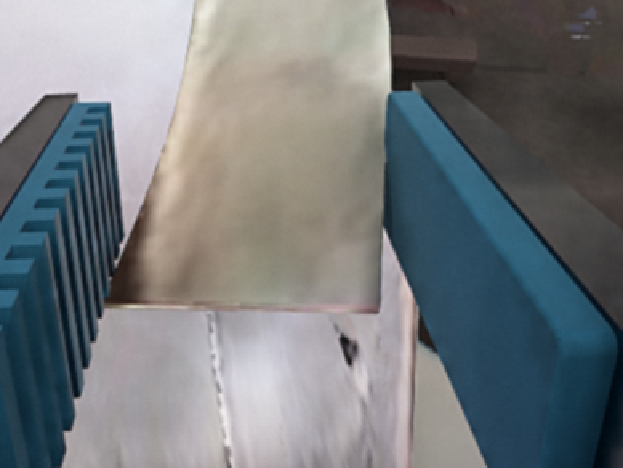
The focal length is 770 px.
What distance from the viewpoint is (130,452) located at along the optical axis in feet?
0.407

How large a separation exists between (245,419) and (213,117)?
0.061 m

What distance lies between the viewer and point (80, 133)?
0.072 m

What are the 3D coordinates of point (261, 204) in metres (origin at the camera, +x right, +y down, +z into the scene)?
(-0.005, -0.003, 0.083)

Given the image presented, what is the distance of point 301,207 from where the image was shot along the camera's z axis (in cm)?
8.3

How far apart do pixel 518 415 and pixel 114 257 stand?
0.160ft

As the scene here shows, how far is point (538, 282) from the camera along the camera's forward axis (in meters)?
0.047

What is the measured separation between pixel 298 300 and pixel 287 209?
0.035 feet

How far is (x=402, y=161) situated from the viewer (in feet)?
0.256

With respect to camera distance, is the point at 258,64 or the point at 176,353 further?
the point at 176,353

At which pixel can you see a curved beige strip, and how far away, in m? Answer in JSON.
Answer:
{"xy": [308, 109], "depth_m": 0.088}

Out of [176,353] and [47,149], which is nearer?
[47,149]

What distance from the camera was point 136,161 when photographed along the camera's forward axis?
151 millimetres

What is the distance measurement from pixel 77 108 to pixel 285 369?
6.9 centimetres

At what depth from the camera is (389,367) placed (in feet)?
0.464

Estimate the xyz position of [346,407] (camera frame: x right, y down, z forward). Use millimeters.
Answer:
(6, 30, 133)

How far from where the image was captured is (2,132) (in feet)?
0.493
